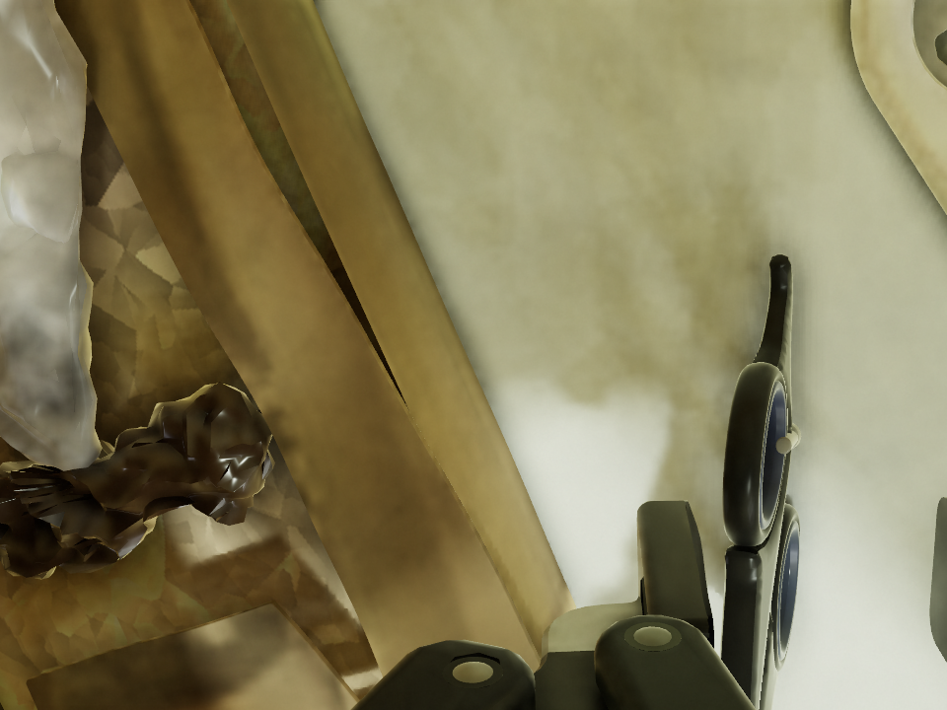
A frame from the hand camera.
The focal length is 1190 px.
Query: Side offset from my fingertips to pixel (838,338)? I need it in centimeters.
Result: About 1.4 centimeters to the right, I think.
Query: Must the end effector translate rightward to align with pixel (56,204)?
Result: no
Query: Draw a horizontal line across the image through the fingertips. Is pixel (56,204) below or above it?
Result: In the image, pixel (56,204) is above the fingertips.
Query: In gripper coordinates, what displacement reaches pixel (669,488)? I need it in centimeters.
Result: Move 1.5 centimeters to the left, 1.2 centimeters down and 5.7 centimeters forward.
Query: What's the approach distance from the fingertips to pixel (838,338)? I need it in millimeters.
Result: Pixel (838,338): 47 millimeters.
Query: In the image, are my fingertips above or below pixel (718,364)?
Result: In the image, the fingertips are below pixel (718,364).
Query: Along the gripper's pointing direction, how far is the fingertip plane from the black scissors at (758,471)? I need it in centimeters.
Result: Around 1.2 centimeters to go.
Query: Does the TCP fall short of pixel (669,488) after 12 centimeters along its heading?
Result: no
